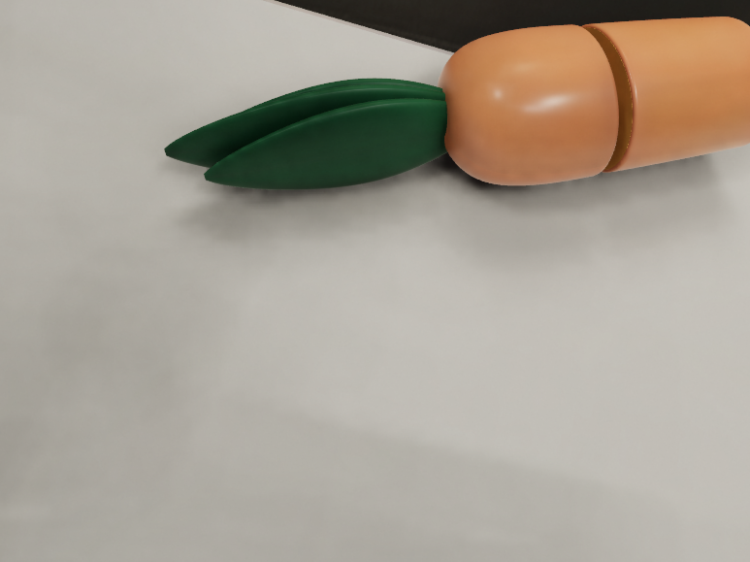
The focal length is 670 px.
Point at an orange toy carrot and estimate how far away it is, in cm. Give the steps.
Pixel: (514, 82)
Edges: (165, 152), (617, 95)
Apparent size = √((617 - 165)² + (152 - 95)²) = 456 px
Actual size ≈ 9.9 cm
Depth = focal length · actual size / apparent size = 670 · 9.9 / 456 = 14.5 cm
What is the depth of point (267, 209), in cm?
15.9
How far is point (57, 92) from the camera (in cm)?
16.7
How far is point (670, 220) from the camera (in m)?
0.17
